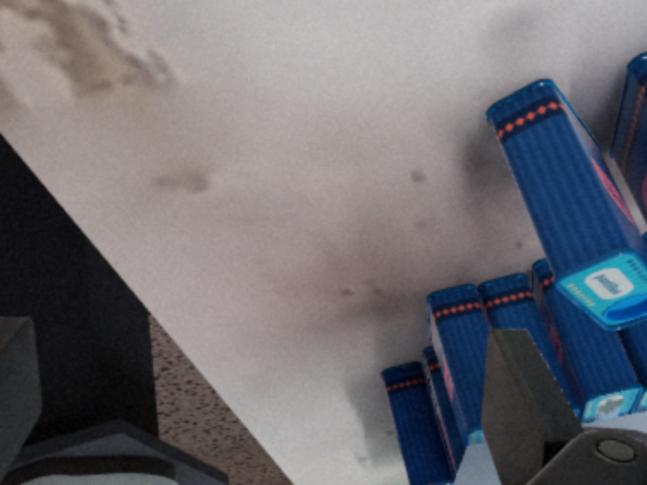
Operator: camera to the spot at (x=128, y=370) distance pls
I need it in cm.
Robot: 80.7 centimetres
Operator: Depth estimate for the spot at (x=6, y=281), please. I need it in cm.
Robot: 81.2 centimetres
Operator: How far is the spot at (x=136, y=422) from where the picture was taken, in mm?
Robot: 791 millimetres
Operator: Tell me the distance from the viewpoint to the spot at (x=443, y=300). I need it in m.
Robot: 0.537 metres
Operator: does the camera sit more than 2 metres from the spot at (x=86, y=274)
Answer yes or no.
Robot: No
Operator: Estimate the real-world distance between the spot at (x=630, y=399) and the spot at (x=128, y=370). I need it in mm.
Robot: 488 millimetres
